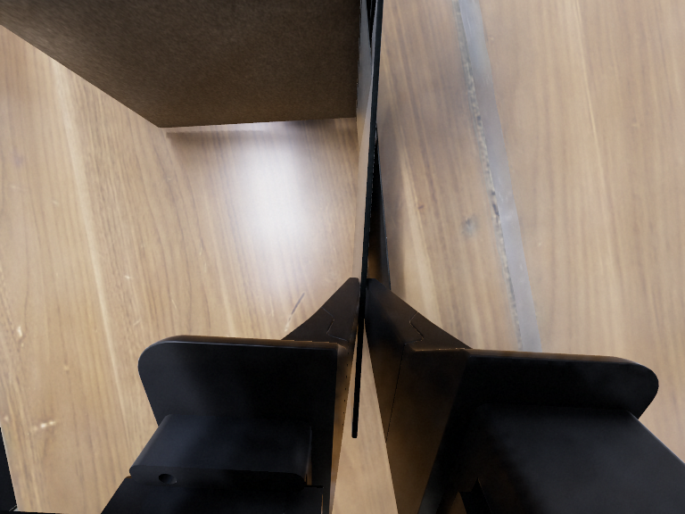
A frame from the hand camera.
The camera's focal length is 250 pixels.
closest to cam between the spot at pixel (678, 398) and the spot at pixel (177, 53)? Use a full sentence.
The nearer to the camera, of the spot at pixel (678, 398) and the spot at pixel (177, 53), is the spot at pixel (177, 53).
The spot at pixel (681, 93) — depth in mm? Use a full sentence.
The depth of the spot at pixel (681, 93) is 223 millimeters.
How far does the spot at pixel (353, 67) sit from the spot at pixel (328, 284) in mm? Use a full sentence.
Going straight from the spot at pixel (328, 284) to the spot at pixel (353, 67) covers 157 millimeters.
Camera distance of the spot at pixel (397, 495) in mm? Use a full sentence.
The spot at pixel (397, 495) appears at a camera distance of 63 millimeters.
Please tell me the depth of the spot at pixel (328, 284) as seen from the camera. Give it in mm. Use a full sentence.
Looking through the camera, the spot at pixel (328, 284) is about 222 millimeters away.
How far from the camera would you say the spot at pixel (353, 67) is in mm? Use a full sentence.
The distance between the lens and the spot at pixel (353, 67) is 151 millimeters.
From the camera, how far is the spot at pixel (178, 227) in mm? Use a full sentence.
The camera depth at the spot at pixel (178, 227) is 219 millimeters.
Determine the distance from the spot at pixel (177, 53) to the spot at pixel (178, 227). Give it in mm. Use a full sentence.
Between the spot at pixel (177, 53) and the spot at pixel (178, 227), the distance is 130 millimeters.
